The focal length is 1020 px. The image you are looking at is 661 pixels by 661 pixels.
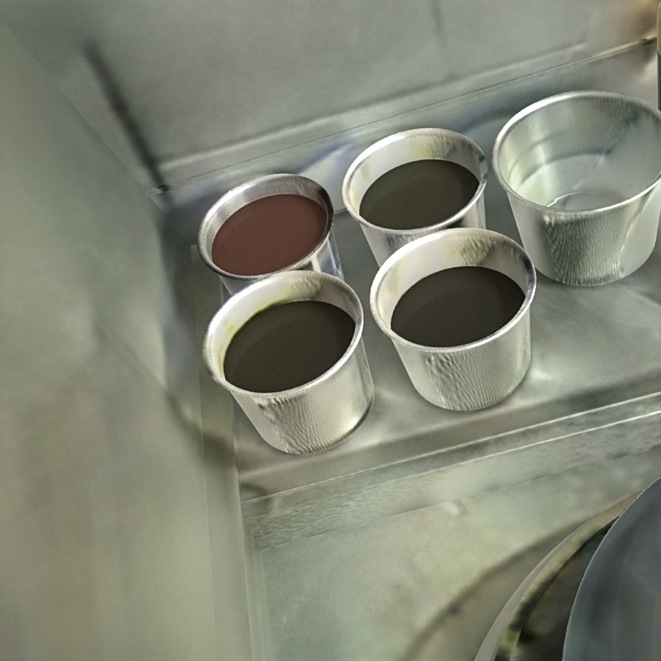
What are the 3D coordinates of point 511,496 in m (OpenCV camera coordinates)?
(0.179, 0.163, 1.002)

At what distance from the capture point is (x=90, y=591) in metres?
0.74

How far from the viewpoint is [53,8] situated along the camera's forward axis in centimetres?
99.3

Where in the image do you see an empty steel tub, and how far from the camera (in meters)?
(593, 142), 1.104 meters

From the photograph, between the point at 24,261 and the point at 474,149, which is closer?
the point at 24,261

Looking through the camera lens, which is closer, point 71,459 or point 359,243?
point 71,459

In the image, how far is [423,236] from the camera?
1.00 meters

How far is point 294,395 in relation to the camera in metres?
0.93

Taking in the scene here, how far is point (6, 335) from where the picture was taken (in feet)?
2.55

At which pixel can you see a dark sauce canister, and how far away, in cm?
(263, 337), 101.7 cm

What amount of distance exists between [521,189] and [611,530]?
485mm

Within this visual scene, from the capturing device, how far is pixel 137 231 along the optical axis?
1099 millimetres

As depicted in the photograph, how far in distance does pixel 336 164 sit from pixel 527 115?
232 millimetres

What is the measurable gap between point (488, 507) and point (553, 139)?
404 mm

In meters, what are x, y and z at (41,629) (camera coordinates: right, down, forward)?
(-0.192, 0.199, 0.675)

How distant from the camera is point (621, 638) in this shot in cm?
71.4

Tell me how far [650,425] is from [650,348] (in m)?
0.08

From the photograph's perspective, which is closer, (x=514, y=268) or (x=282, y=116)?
(x=514, y=268)

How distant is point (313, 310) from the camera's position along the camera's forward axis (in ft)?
3.36
